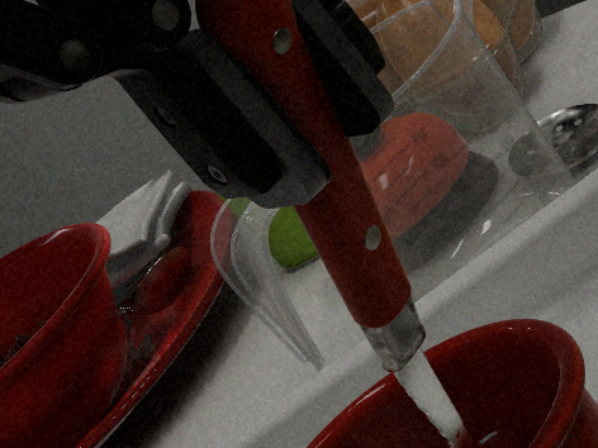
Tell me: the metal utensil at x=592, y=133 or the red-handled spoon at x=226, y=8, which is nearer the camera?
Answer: red-handled spoon
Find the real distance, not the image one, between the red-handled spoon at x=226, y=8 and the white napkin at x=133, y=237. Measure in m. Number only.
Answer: 0.576
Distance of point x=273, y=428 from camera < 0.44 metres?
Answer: no
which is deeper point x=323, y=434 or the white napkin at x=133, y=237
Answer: white napkin at x=133, y=237
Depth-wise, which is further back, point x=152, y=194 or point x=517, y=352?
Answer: point x=152, y=194
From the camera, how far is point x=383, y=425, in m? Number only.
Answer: 0.557
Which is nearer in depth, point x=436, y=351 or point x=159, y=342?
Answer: point x=436, y=351
